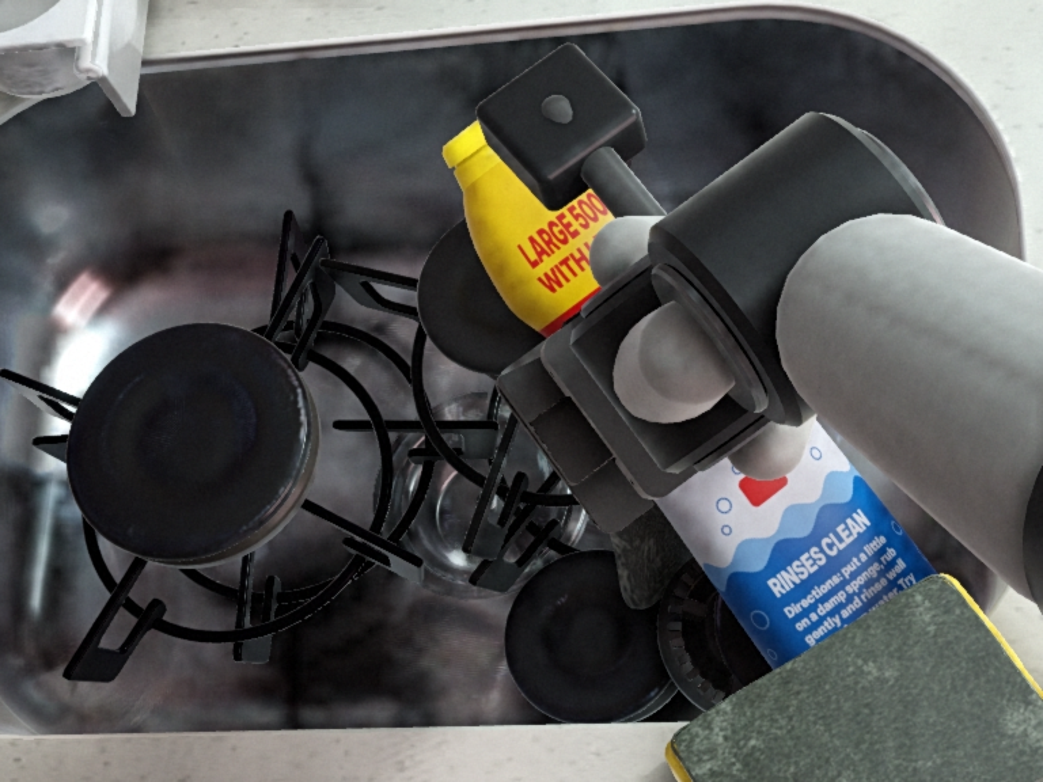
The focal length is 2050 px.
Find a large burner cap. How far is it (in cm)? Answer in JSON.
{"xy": [150, 467], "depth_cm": 80.5}
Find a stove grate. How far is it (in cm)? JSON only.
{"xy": [109, 661], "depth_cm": 82.4}
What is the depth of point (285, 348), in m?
0.88
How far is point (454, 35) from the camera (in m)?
0.83
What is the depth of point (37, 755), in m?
0.74
